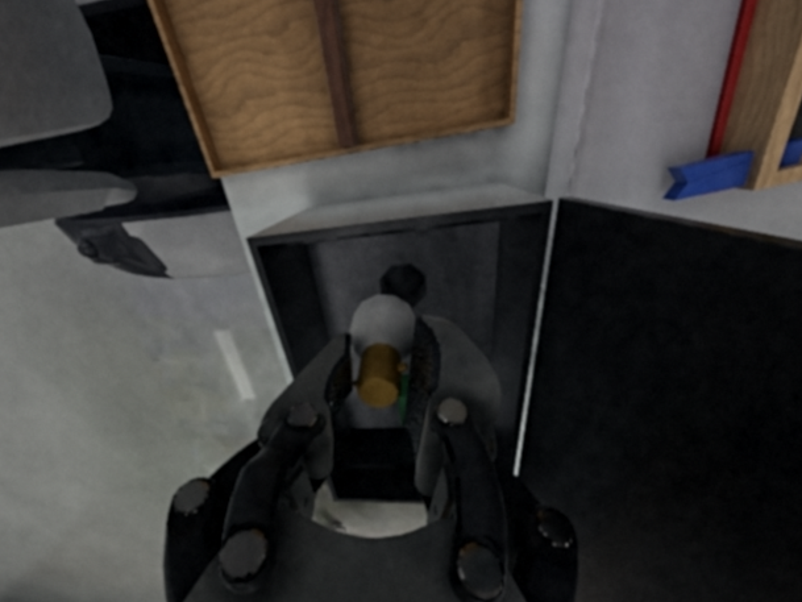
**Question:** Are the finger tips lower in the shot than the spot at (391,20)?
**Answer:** Yep

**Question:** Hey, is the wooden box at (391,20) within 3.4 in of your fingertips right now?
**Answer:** Nope

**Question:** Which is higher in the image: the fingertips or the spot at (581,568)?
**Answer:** The fingertips

